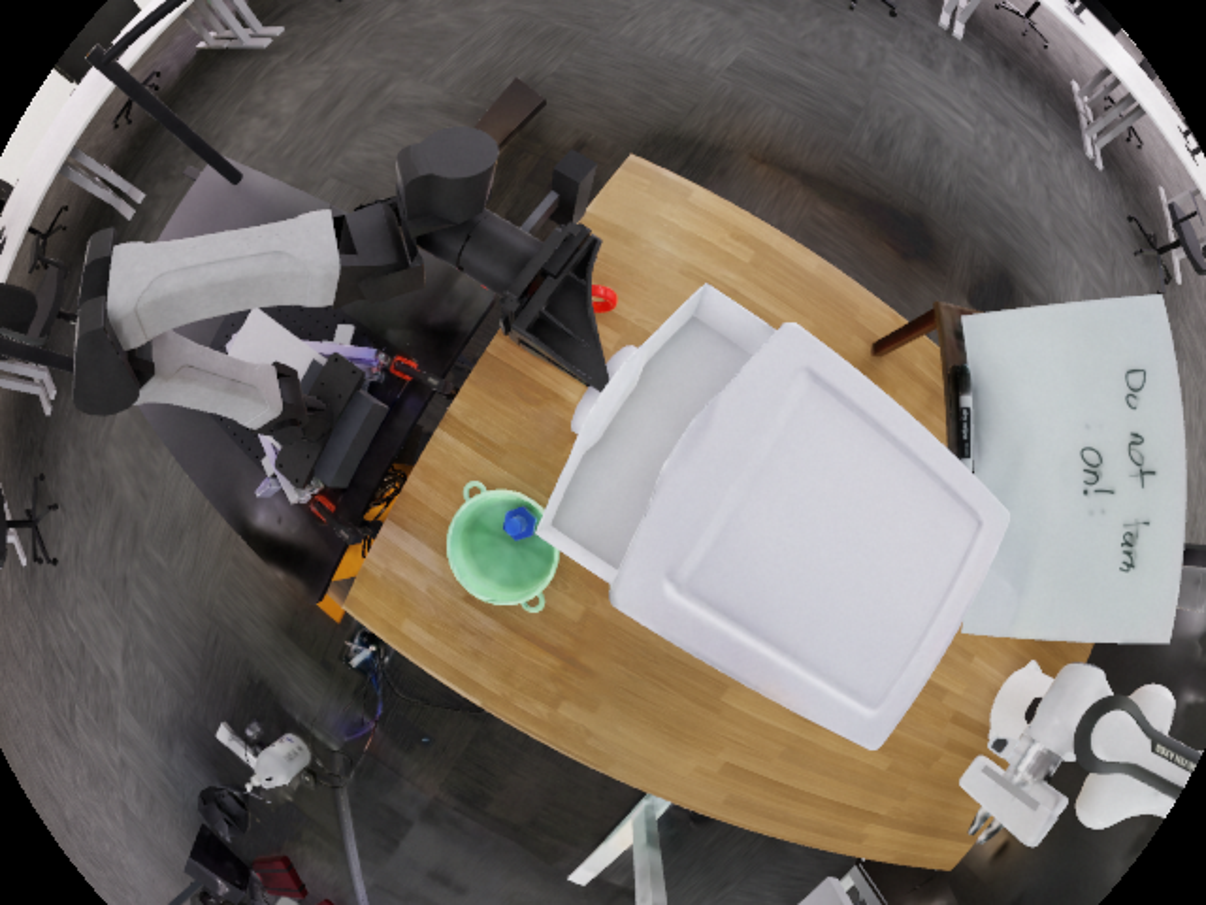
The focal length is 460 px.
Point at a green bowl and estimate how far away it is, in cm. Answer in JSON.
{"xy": [522, 564], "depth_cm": 64.0}
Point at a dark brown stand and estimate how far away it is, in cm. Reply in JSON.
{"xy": [954, 349], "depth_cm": 46.4}
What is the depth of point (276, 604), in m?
1.350
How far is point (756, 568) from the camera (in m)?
0.339
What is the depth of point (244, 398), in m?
0.377
